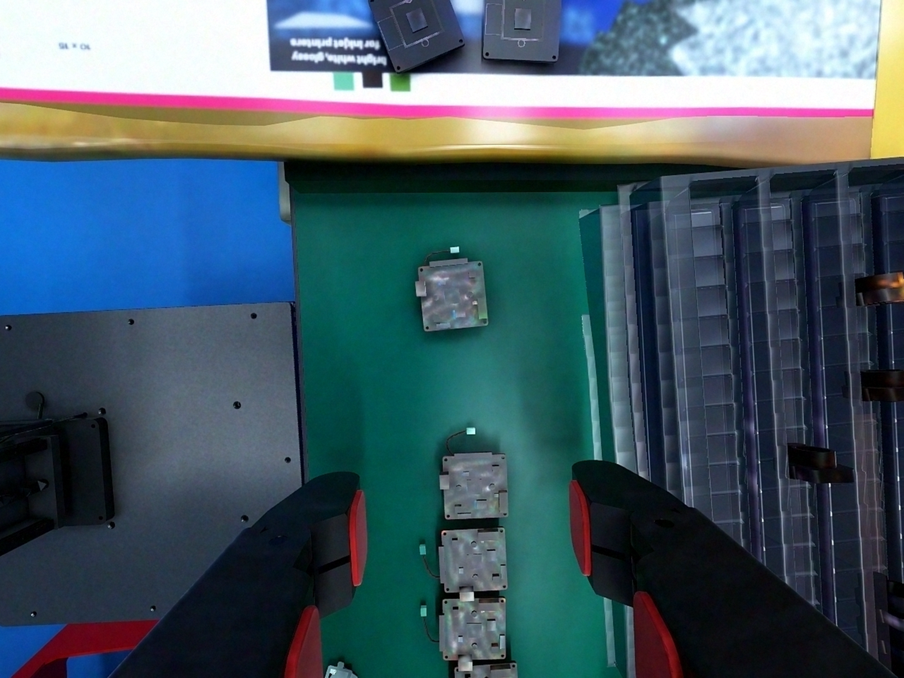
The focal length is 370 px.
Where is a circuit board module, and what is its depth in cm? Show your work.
Location: (481, 557)
Endpoints: (461, 528), (465, 600)
Apparent size = sqrt((465 - 461)**2 + (600 - 528)**2) = 72 px
True size ~ 4.1 cm
Distance from the camera = focal length * true size / apparent size = 370 * 4.1 / 72 = 21.1 cm
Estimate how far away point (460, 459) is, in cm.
22.2
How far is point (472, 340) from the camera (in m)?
0.235
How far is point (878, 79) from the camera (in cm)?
19.7
